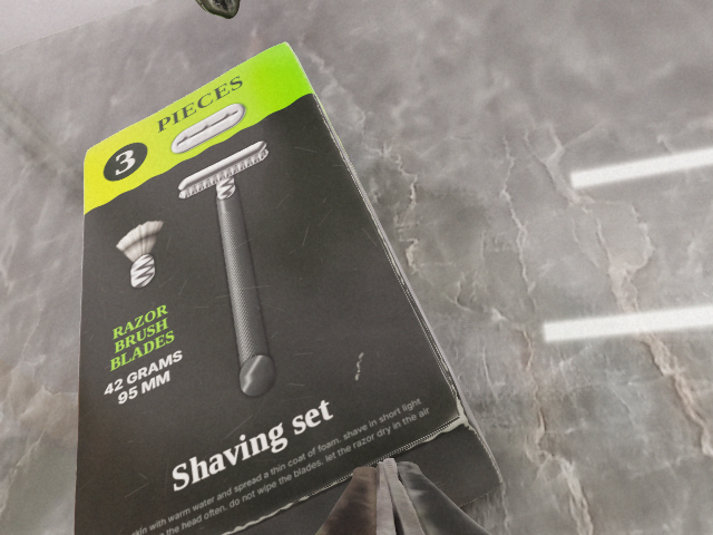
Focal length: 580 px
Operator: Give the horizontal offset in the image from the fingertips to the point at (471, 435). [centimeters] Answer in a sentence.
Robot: The horizontal offset in the image from the tool tip to the point at (471, 435) is 2.1 centimeters to the right.
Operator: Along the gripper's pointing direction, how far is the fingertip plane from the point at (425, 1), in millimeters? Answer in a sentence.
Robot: Looking down the gripper's axis, the fingertips are behind the point at (425, 1) by 283 millimeters.
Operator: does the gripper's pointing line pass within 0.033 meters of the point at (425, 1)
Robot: Nope.
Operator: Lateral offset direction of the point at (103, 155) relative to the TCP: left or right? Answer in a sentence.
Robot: The side of the gripper that the point at (103, 155) is on is the left.
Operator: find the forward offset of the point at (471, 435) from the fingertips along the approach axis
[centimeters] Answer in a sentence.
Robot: The forward offset of the point at (471, 435) from the gripper's fingertips along the approach axis is 2.5 centimeters.
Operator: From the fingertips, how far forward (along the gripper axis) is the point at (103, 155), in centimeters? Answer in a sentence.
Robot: For the fingertips to be even with the point at (103, 155), the arm must advance 16.2 centimeters.
